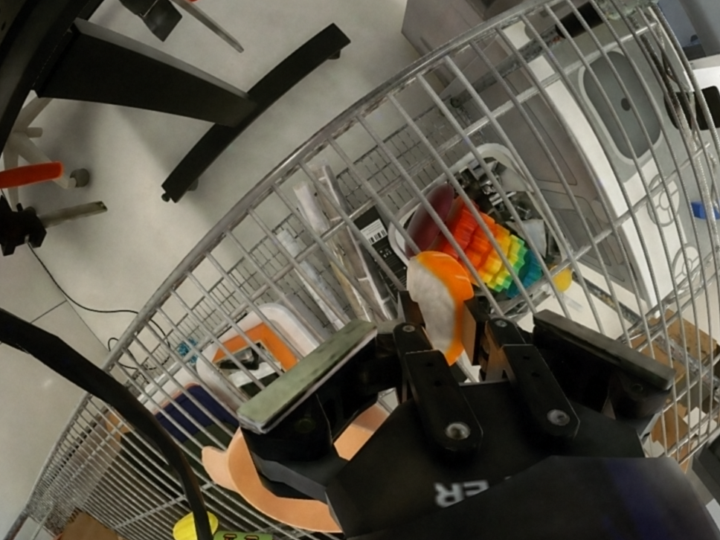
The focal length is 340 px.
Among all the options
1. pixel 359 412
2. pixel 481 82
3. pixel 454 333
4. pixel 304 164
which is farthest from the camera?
pixel 481 82

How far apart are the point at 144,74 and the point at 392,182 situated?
1.319 ft

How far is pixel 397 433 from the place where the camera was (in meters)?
0.08

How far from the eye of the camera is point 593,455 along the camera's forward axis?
5.8 centimetres

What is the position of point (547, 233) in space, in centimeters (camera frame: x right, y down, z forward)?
(39.2, -8.3, 64.6)

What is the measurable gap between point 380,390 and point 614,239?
540mm

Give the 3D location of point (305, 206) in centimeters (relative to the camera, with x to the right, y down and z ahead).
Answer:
(-11.9, -13.9, 73.0)

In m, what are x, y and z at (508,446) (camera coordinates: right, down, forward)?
(0.035, 0.041, 0.067)

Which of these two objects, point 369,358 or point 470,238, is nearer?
point 369,358

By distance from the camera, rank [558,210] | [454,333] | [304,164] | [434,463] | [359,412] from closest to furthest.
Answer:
[434,463]
[359,412]
[454,333]
[304,164]
[558,210]

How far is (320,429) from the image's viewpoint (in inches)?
2.99

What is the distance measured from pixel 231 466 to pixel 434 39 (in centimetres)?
80.9

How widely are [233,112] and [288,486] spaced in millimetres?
777

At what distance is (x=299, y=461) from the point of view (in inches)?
2.96

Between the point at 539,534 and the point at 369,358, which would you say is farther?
the point at 369,358

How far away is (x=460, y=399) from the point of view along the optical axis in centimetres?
7.7

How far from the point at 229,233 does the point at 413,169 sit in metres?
0.11

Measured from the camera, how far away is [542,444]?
66mm

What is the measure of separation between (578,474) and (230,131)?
0.90 meters

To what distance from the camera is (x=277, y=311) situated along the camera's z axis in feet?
2.13

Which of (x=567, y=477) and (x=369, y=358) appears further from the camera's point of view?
(x=369, y=358)

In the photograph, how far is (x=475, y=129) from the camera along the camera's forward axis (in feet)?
0.57

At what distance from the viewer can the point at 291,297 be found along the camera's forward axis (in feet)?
2.60
